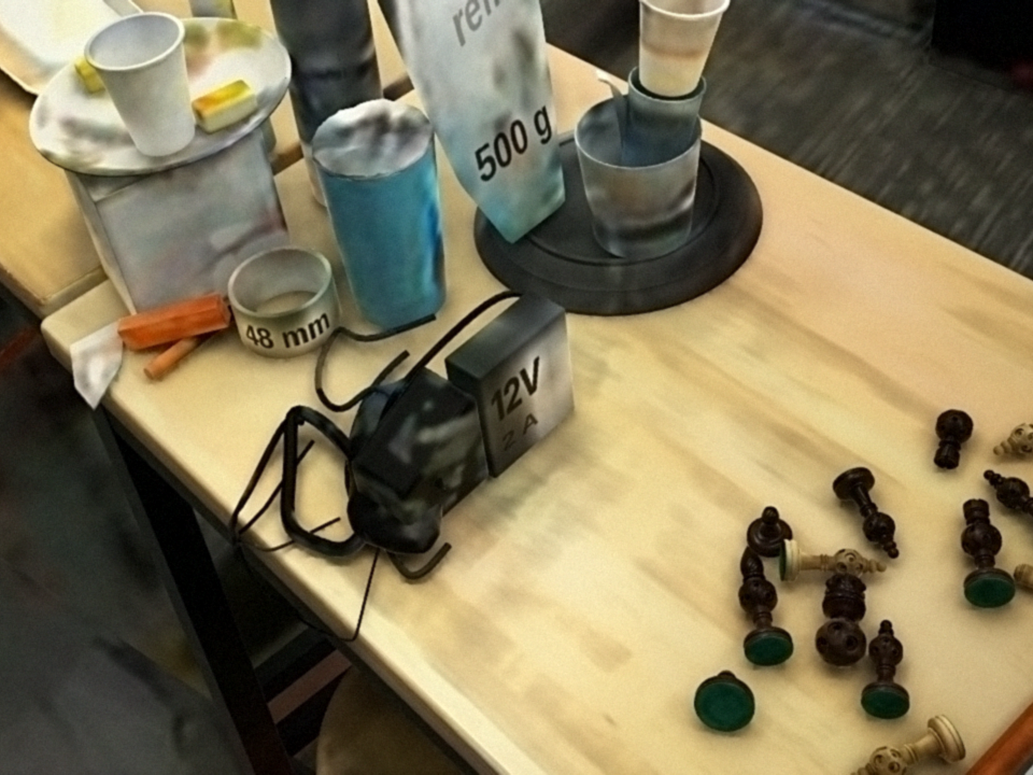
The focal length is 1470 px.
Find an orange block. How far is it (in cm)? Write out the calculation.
Pixel: (169, 324)
Opposite edges: (74, 383), (216, 293)
Apparent size = sqrt((216 - 74)^2 + (383 - 293)^2) = 168 px
Actual size ≈ 14.5 cm
Depth = focal length * actual size / apparent size = 1470 * 14.5 / 168 = 126.9 cm
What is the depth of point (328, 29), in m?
1.242
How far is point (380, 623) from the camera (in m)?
1.050
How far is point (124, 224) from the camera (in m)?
1.222
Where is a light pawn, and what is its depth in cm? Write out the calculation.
Pixel: (801, 563)
Opposite edges: (779, 560), (874, 560)
Apparent size = 874 - 779 = 95 px
Actual size ≈ 6.2 cm
Depth = focal length * actual size / apparent size = 1470 * 6.2 / 95 = 95.9 cm
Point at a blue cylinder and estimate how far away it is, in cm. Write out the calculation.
Pixel: (380, 182)
Opposite edges: (333, 228), (438, 197)
Apparent size = sqrt((438 - 333)^2 + (228 - 197)^2) = 109 px
Actual size ≈ 8.9 cm
Depth = focal length * actual size / apparent size = 1470 * 8.9 / 109 = 120.0 cm
